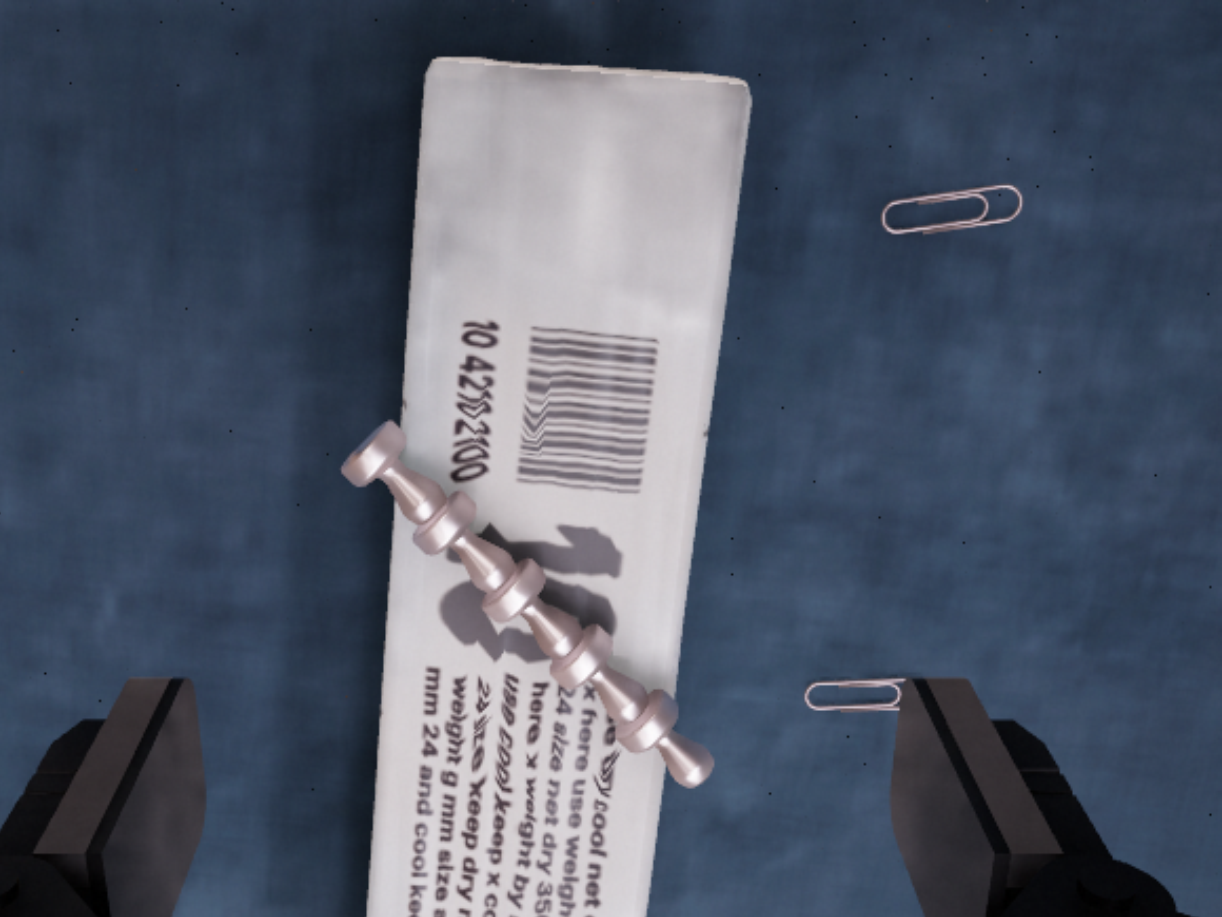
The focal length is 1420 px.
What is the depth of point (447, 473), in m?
0.229
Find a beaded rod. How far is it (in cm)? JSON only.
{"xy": [652, 711], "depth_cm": 23.2}
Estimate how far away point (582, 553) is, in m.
0.232
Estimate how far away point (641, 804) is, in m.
0.244
